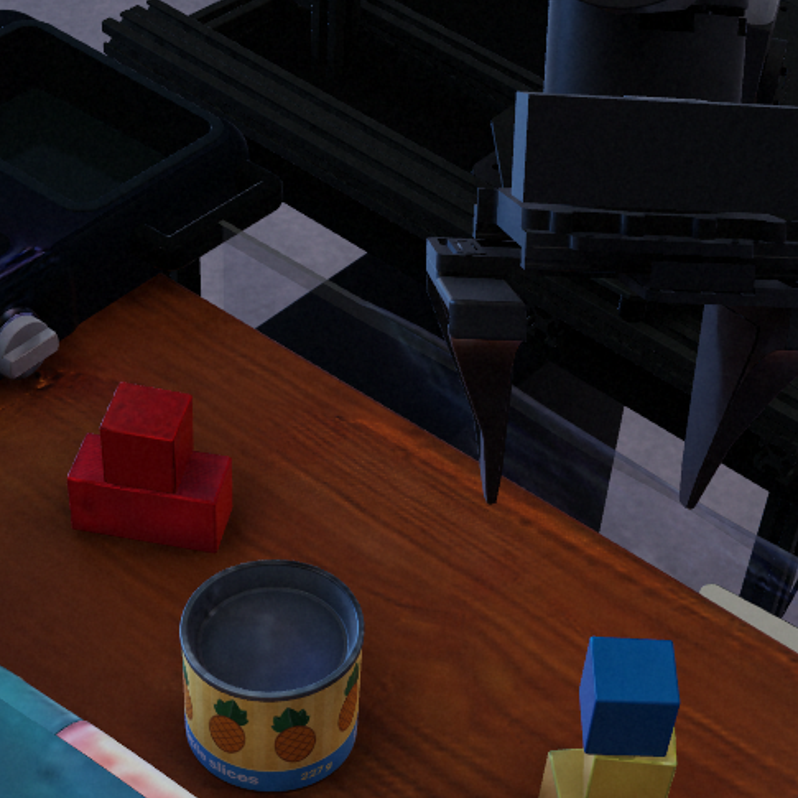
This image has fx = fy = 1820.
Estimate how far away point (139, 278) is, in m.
0.85
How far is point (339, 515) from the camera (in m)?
0.77
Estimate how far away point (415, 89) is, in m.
1.05
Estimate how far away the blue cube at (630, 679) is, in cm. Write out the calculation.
Actual size ≈ 4.0 cm
Opposite edges: (628, 754), (632, 638)
Size in pixels = √((632 − 628)² + (754 − 638)²) = 116 px
Distance from the camera = focal length × actual size ÷ size in pixels = 1820 × 4.0 ÷ 116 = 62.8 cm
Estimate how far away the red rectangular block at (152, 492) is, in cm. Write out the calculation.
Actual size ≈ 6.7 cm
Opposite edges: (67, 478), (231, 506)
Size in pixels = √((231 − 67)² + (506 − 478)²) = 166 px
Distance from the camera = focal length × actual size ÷ size in pixels = 1820 × 6.7 ÷ 166 = 73.5 cm
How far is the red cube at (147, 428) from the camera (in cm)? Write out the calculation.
Actual size ≈ 4.0 cm
Opposite edges: (138, 488), (154, 388)
Size in pixels = √((154 − 138)² + (488 − 388)²) = 101 px
Distance from the camera = focal length × actual size ÷ size in pixels = 1820 × 4.0 ÷ 101 = 72.1 cm
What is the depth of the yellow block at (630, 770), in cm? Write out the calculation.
Actual size ≈ 3.3 cm
Opposite edges: (584, 770), (674, 770)
Size in pixels = 674 − 584 = 90 px
Distance from the camera = focal length × actual size ÷ size in pixels = 1820 × 3.3 ÷ 90 = 66.7 cm
